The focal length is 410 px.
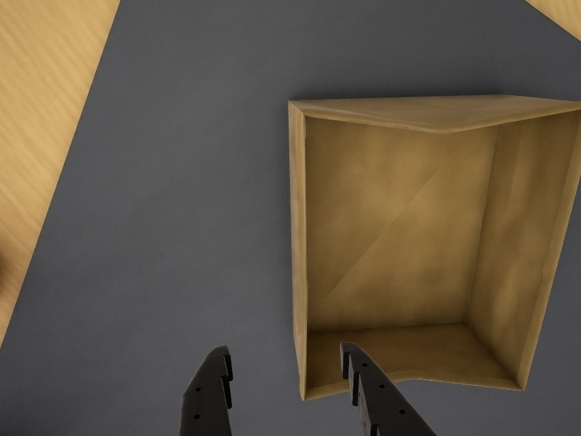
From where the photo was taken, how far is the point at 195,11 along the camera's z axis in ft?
0.551

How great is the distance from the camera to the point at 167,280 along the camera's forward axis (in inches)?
8.19

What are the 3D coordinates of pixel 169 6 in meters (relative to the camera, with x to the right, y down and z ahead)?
(-0.049, -0.085, 0.167)

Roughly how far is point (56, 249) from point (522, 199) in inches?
8.61

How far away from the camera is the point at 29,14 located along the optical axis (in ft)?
0.544

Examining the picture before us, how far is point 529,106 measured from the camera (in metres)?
0.152

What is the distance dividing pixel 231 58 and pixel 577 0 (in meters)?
0.156

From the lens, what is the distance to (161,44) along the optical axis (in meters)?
0.171

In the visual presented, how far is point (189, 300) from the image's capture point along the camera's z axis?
0.213 metres

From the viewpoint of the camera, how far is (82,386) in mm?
226

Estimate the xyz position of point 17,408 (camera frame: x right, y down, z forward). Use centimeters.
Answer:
(-15.4, 10.7, 22.7)

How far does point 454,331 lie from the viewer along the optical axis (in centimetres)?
22.0

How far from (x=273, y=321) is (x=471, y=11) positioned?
17.6 centimetres

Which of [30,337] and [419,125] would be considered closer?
[419,125]

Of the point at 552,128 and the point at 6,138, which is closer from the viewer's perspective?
the point at 552,128

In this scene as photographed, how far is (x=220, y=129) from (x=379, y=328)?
13.8cm

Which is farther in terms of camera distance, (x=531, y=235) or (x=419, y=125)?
(x=531, y=235)
